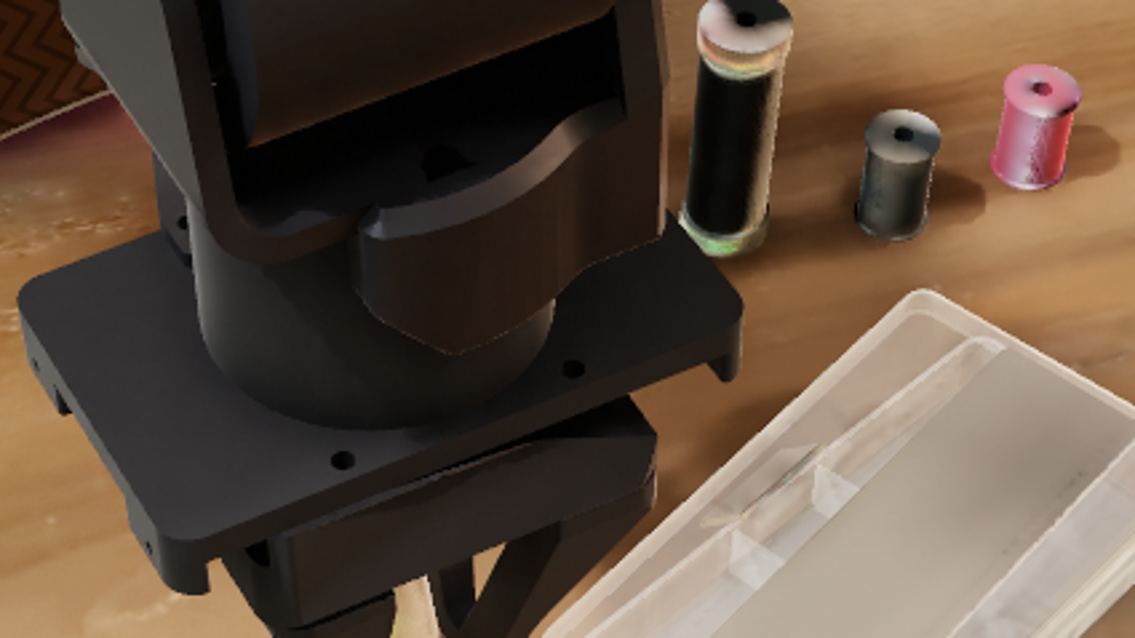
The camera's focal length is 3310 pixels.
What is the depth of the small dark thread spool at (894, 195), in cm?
76.6
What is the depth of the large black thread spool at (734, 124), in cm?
70.3
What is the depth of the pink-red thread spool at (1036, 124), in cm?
74.7
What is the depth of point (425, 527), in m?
0.52
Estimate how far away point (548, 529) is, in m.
0.54
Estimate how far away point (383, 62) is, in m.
0.45
